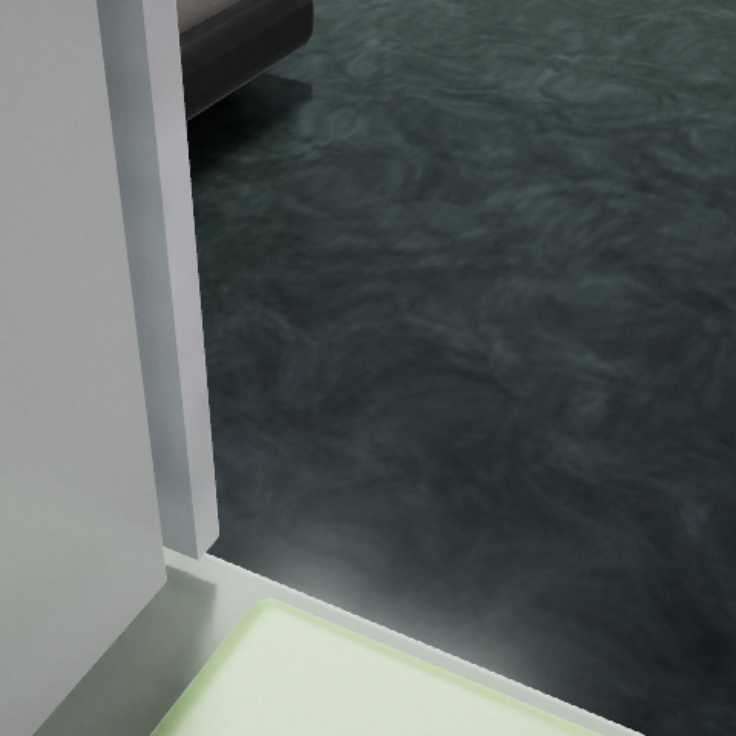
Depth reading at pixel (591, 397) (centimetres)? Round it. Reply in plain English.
The distance between the lens and pixel (591, 397) is 76 centimeters.
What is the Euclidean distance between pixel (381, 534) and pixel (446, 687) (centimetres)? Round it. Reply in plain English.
The direct distance between pixel (381, 534) and pixel (446, 687) works out to 29 centimeters.
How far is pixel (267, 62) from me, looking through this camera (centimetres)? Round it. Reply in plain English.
Pixel (267, 62) is at a depth of 106 centimeters.
